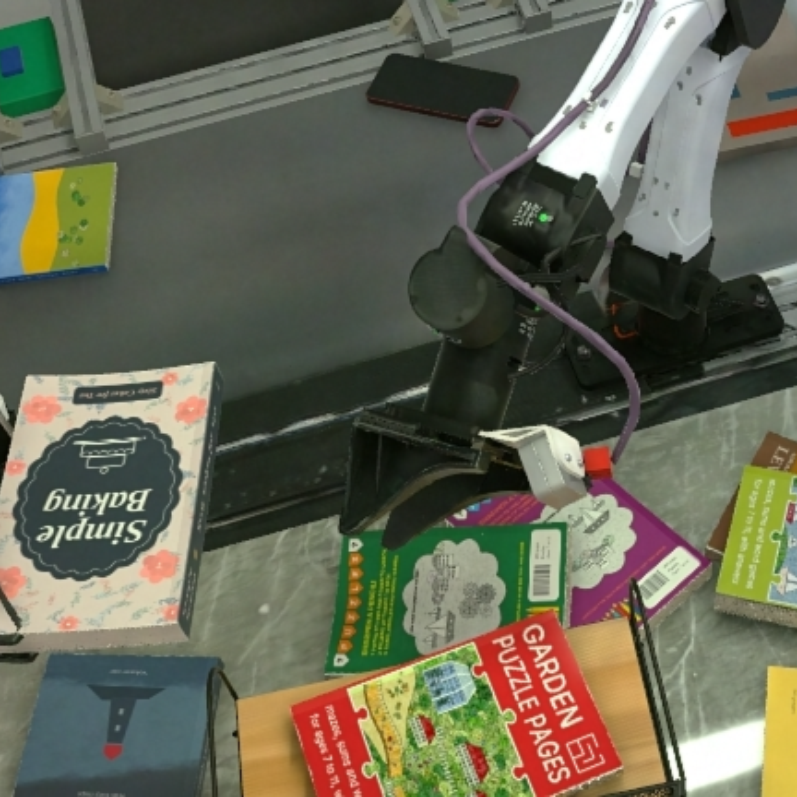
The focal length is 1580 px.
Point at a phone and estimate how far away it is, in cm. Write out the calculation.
Position in the image: (419, 82)
Edges: (374, 76), (510, 103)
Size in the image = √((510 - 374)² + (103 - 76)²) = 139 px
True size ≈ 15.7 cm
Distance = focal length · true size / size in the image = 1580 · 15.7 / 139 = 178.5 cm
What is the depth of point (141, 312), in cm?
155.6
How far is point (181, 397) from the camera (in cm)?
102.2
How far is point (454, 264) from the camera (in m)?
1.041
